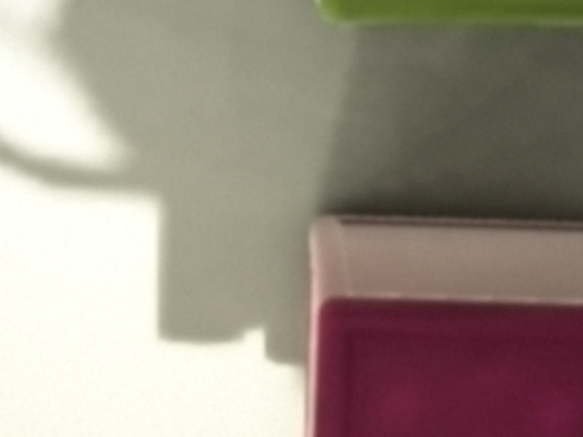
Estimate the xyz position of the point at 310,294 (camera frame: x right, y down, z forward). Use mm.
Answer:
(3, 13, 226)

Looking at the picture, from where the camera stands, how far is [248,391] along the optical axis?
235 millimetres

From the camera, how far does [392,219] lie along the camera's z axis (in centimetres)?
22.4

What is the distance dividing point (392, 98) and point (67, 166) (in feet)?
0.184

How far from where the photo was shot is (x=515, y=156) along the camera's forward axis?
226 mm

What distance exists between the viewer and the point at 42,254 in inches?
9.02

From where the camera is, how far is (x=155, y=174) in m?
0.226

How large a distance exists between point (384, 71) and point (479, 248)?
1.36 inches

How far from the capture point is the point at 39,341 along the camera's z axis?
0.764 feet

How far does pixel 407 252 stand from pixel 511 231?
2.4 centimetres

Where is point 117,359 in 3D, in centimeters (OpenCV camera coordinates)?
(-3.0, 2.5, 23.4)

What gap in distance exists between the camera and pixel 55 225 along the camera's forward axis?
0.228 m

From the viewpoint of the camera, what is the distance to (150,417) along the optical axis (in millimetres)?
236

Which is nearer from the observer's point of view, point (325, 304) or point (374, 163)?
point (325, 304)

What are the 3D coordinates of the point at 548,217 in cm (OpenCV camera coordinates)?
(4.3, 0.0, 22.8)

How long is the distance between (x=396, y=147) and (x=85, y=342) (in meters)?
0.064

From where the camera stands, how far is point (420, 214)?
0.747 ft

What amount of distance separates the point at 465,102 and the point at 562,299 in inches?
2.02

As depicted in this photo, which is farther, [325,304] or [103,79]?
[103,79]
